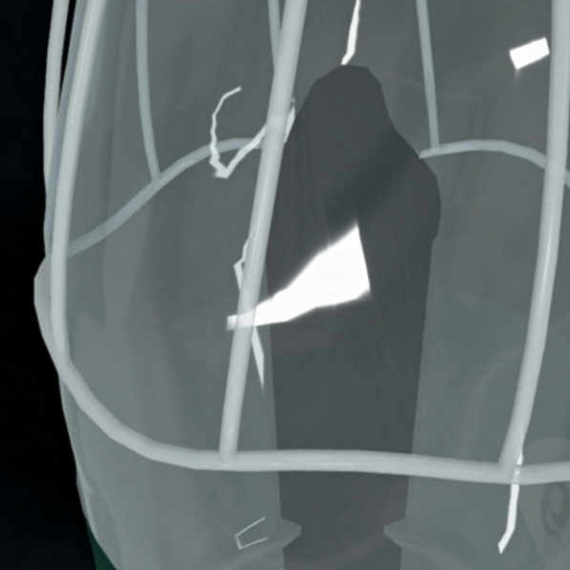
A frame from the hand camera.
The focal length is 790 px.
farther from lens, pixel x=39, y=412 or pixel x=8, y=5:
pixel x=39, y=412
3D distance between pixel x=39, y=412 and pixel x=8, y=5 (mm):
62
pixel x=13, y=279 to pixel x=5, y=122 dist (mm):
23
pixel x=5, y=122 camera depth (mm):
99
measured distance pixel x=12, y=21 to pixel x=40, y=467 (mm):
73
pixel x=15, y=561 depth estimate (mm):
143
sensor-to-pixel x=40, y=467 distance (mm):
131
